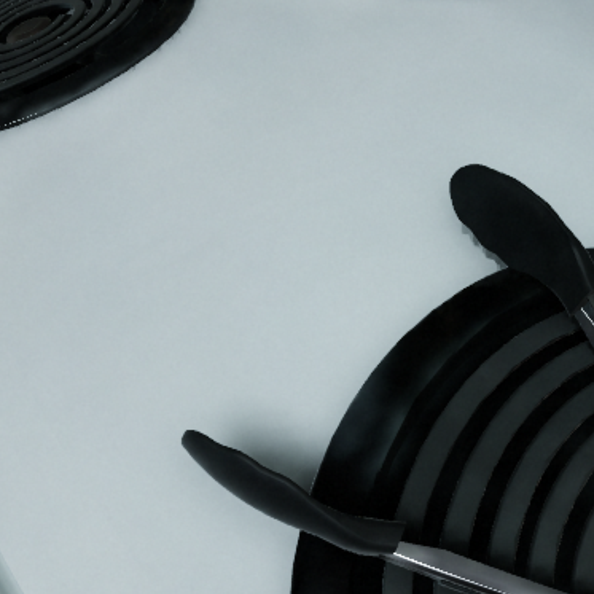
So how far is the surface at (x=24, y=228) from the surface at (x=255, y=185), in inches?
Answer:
~3.7in
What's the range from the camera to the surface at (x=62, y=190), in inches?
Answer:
~8.4in
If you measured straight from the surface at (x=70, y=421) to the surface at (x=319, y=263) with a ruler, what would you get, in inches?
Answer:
~3.7in
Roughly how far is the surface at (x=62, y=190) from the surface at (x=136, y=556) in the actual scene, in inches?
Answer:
~5.8in
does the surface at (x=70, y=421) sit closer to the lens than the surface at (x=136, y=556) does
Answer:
no
